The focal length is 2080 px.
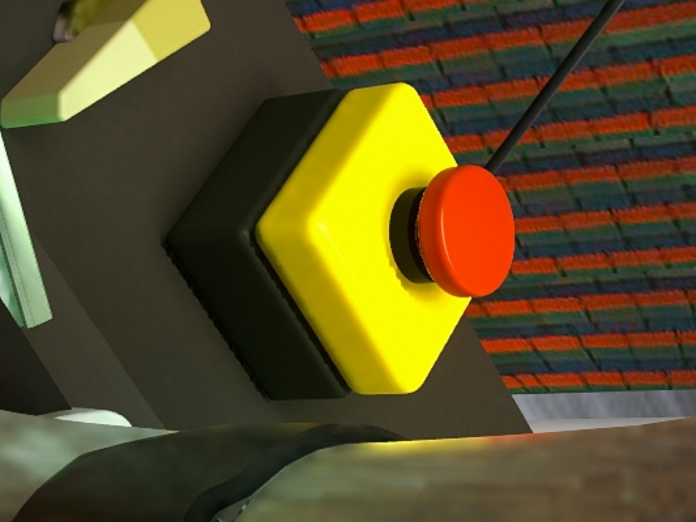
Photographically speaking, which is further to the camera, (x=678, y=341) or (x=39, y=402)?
(x=678, y=341)

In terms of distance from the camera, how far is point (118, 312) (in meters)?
0.627

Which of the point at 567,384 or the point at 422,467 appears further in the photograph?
the point at 567,384

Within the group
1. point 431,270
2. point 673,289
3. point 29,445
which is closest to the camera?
point 29,445

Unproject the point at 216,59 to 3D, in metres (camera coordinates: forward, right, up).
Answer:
(0.669, -0.042, 0.065)

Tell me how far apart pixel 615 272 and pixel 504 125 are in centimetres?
14.7

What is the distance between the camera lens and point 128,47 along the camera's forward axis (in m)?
0.600

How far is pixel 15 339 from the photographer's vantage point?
0.521 m

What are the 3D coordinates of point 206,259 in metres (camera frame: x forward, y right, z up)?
(0.637, -0.043, 0.001)

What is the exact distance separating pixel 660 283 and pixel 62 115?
96.8cm

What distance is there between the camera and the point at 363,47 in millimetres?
1444

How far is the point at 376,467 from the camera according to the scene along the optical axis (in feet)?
1.226

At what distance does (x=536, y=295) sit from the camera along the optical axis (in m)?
1.564

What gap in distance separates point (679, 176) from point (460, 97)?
16.0 cm

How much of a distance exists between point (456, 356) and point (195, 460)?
37.2 centimetres

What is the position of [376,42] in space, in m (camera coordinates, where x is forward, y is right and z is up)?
(1.435, 0.020, 0.151)

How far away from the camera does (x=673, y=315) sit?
151.5 cm

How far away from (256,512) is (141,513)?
0.024 metres

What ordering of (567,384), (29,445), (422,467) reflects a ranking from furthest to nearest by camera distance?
(567,384) > (29,445) > (422,467)

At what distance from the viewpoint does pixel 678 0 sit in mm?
1293

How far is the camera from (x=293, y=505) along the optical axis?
1.221ft

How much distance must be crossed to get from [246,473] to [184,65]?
0.294 metres

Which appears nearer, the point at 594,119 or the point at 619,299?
the point at 594,119
